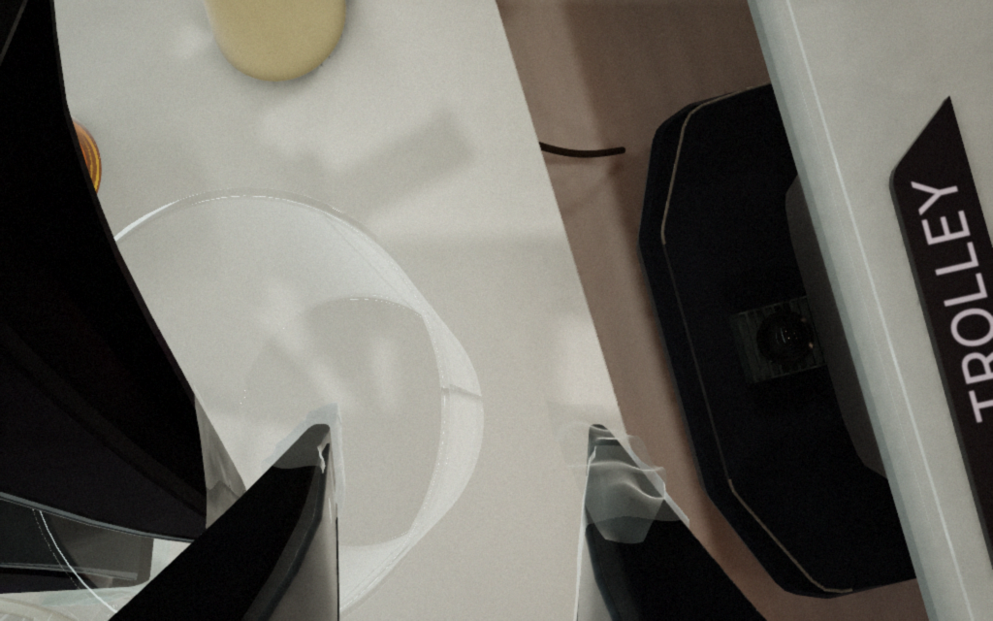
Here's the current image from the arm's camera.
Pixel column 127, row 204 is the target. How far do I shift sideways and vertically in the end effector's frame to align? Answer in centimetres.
Move 13.4 cm left and 7.6 cm down.
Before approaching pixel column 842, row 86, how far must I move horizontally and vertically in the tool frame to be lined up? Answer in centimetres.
Shift 12.8 cm right and 3.2 cm down.
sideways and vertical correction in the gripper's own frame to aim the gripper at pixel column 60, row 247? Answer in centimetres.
Go 4.7 cm left and 1.7 cm up.
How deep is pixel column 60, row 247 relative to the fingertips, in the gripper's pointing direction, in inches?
0.8 in.
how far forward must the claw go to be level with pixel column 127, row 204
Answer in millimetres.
Looks like 237 mm.
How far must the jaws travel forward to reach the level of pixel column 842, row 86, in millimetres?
Close to 240 mm.
